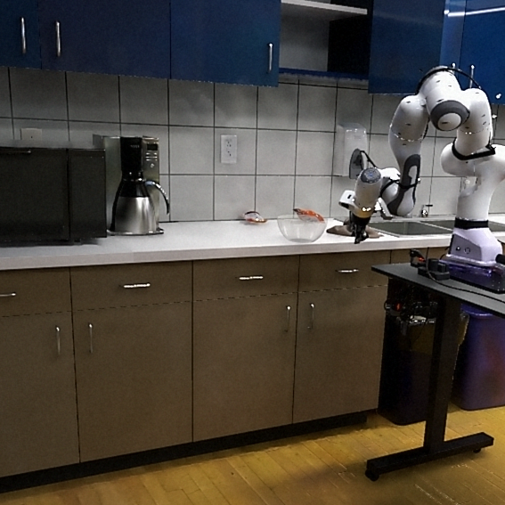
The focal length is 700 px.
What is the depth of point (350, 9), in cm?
282.5
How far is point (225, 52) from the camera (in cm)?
257.8
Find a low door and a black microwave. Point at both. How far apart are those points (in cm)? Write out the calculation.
Low door: pixel (117, 360), depth ≈ 247.1 cm
Black microwave: pixel (4, 208), depth ≈ 226.9 cm
Gap across the image ≈ 58.6 cm
Depth gap = 247.1 - 226.9 = 20.2 cm
Straight-line distance = sqrt(gap across the image^2 + depth gap^2) = sqrt(58.6^2 + 20.2^2) = 62.0 cm
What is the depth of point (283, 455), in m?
2.869
